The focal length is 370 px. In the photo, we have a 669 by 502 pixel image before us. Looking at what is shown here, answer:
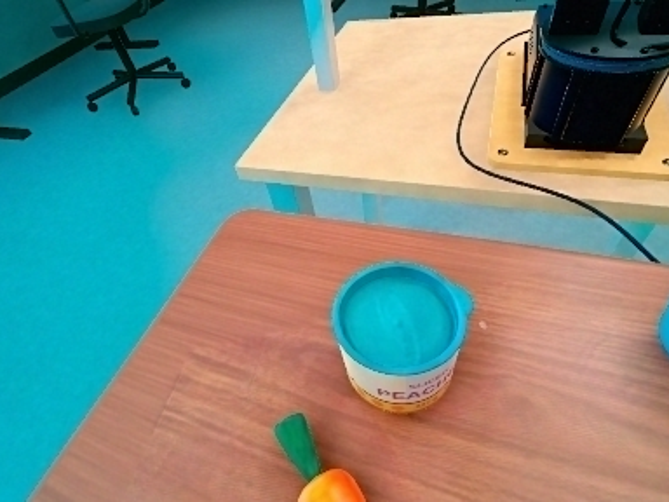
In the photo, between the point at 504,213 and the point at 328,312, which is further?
the point at 504,213

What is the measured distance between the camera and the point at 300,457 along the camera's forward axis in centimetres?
17.7

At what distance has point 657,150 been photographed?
31.9 cm

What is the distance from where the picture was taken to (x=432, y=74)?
0.479 meters

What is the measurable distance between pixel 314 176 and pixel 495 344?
0.231 meters

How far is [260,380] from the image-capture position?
0.228 metres

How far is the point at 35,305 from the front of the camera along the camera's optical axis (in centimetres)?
124.4

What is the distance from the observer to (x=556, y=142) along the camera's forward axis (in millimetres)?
325

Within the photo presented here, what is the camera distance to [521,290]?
0.813ft

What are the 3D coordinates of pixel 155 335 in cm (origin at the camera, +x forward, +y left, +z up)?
(26.0, 12.7, -6.0)

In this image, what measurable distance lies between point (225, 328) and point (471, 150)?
0.907ft

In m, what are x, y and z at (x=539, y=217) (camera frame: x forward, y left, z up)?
(1.219, -0.645, 0.108)

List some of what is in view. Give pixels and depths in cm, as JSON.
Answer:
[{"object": "can", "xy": [398, 389], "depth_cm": 17.9}, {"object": "orange carrot", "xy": [302, 448], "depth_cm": 17.8}]

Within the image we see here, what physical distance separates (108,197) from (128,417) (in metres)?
1.681

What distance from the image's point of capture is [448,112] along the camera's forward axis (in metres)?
0.415

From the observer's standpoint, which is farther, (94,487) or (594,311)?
(594,311)

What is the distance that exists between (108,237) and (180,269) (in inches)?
16.01

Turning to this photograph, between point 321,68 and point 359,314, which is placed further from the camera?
point 321,68
